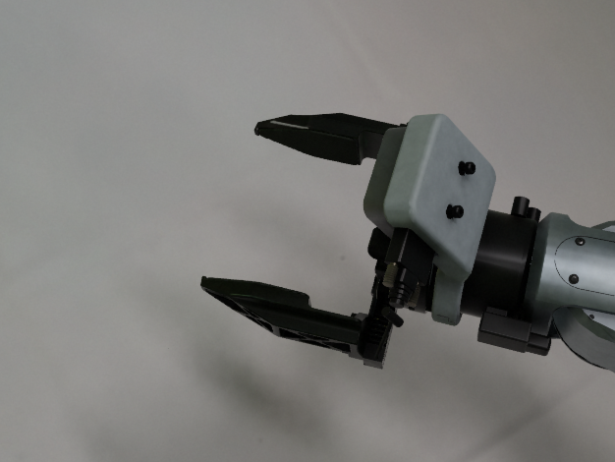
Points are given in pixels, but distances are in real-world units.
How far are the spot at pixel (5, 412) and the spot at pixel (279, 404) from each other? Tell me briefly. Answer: I'd say 15 cm.
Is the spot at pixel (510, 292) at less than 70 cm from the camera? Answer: yes
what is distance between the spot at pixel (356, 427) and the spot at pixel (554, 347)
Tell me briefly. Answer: 15 cm
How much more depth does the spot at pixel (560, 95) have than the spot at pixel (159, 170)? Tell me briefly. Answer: Around 13 cm, I think.
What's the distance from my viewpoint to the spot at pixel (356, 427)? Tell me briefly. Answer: Estimated at 66 cm.
